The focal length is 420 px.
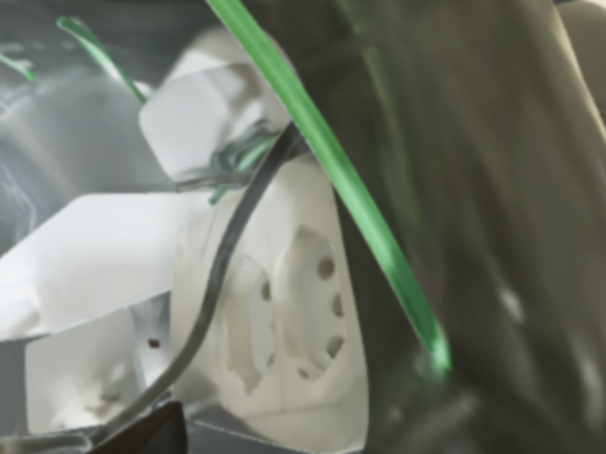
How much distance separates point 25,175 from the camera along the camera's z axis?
190 mm

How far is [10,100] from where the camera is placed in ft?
0.438

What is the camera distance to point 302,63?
7.5 cm

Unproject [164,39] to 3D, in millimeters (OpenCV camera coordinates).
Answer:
(-37, -51, 104)

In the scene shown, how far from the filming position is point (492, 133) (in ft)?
0.127

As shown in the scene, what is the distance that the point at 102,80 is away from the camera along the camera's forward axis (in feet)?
0.393

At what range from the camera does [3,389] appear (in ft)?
0.509

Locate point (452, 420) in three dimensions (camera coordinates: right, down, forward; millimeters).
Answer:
(19, 24, 46)

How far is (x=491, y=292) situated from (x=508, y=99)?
22mm

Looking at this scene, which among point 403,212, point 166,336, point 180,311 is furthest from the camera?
point 166,336

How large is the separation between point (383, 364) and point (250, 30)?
0.141 ft

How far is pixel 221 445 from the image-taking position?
14.4cm

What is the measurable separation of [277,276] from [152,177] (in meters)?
0.099

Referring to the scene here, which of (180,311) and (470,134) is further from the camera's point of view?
(180,311)

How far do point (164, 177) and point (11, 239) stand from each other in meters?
0.110

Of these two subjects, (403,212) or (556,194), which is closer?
(556,194)

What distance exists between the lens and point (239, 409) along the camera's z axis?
94 millimetres

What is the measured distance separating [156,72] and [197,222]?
49mm

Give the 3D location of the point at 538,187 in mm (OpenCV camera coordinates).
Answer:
(22, -3, 35)

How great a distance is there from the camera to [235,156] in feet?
0.436

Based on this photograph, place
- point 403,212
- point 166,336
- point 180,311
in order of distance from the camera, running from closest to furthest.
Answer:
point 403,212 → point 180,311 → point 166,336

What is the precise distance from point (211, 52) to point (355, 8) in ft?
0.204
